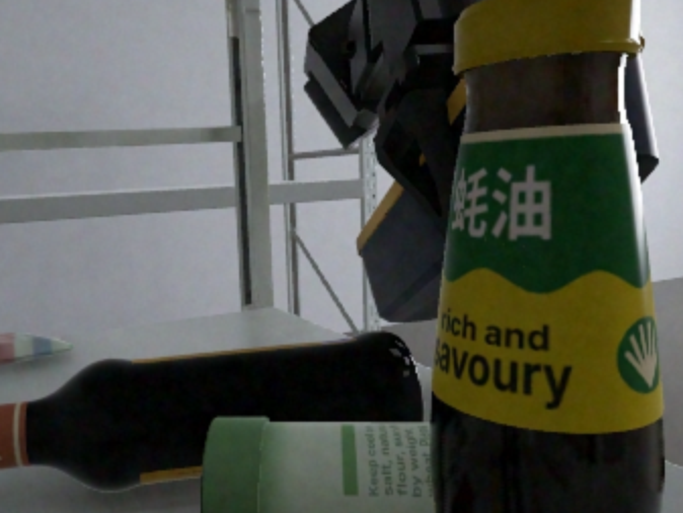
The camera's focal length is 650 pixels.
### I'd like to know the distance between the point at (428, 272) and the dark soy sauce bottle at pixel (76, 422). Answer in mm. Just the number.
227

### Where along the depth axis is the brown sauce bottle at pixel (542, 384), counting from the camera in mm? Just the number.
138

### Please report the distance between the lens and the point at (617, 297). Answer in mm. Just the number.
138

### Please give distance of the point at (311, 475) from the brown sauce bottle at pixel (542, 384). Answer in mm. Just the number.
113

### Does the dark soy sauce bottle at pixel (76, 422) appear deeper in the image than the point at (544, 507)? Answer yes or no.
yes

### Okay, the point at (623, 489) versus the point at (452, 110): which one's closer to the camera?
point at (623, 489)

